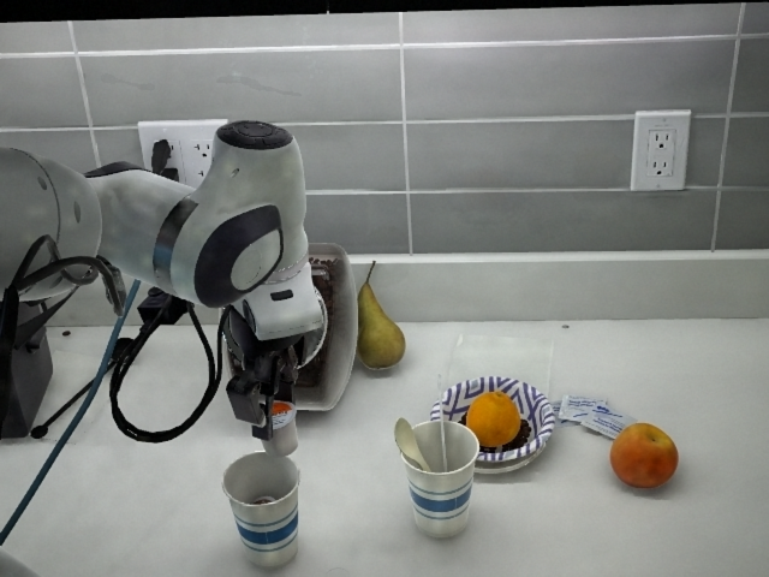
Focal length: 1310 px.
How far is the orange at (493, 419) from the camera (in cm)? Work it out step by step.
Actual size ≈ 6.6 cm
Opposite edges: (477, 396), (509, 440)
Apparent size = √((509 − 477)² + (440 − 396)²) = 54 px
Distance from the camera = focal length × actual size / apparent size = 1310 × 6.6 / 54 = 160.1 cm
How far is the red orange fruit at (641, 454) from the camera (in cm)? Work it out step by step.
Actual size ≈ 7.7 cm
Opposite edges: (620, 433), (668, 481)
Apparent size = √((668 − 620)² + (481 − 433)²) = 68 px
Distance from the camera = focal length × actual size / apparent size = 1310 × 7.7 / 68 = 148.3 cm
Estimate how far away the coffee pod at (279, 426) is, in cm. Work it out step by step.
Actual size ≈ 6.1 cm
Opposite edges: (279, 400), (279, 457)
Apparent size = 457 − 400 = 57 px
Distance from the camera = focal length × actual size / apparent size = 1310 × 6.1 / 57 = 140.2 cm
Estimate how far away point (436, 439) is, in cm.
149.5
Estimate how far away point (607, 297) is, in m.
1.781
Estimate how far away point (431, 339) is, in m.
1.788
